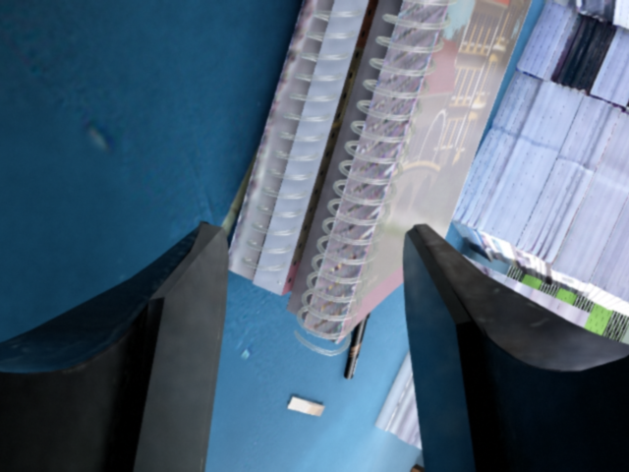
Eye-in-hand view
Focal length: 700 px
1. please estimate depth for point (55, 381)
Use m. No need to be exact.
0.07 m, roughly.
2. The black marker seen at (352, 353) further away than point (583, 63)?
No.
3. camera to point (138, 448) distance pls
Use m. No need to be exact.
Roughly 0.09 m from the viewpoint.
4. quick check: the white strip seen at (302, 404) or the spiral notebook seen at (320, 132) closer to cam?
The closer one is the spiral notebook.
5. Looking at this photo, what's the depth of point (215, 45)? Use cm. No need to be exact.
31 cm from the camera.
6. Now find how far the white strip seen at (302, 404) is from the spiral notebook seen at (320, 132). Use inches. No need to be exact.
roughly 14 in
